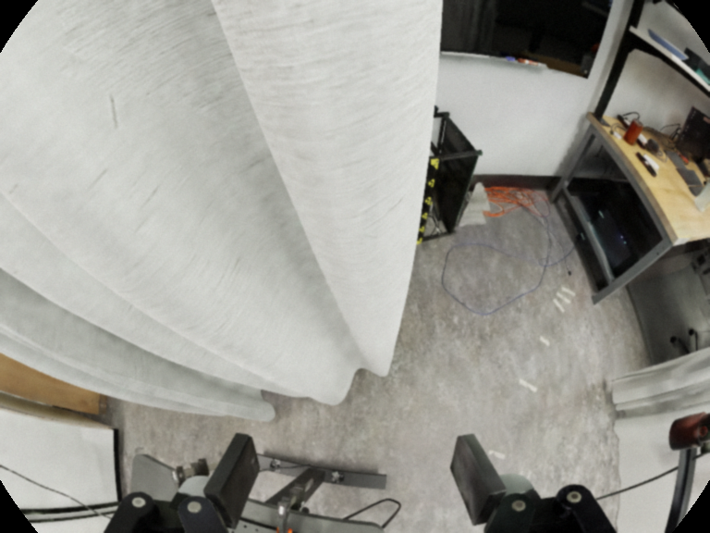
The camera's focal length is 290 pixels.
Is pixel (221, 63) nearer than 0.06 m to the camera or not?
No.

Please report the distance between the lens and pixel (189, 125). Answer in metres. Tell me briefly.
From the lens, pixel (189, 125) is about 0.164 m away.

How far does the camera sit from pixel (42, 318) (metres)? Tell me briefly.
Pixel (42, 318) is at a depth of 0.260 m.

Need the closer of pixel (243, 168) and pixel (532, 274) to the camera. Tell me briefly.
Between pixel (243, 168) and pixel (532, 274), the one more in the foreground is pixel (243, 168).

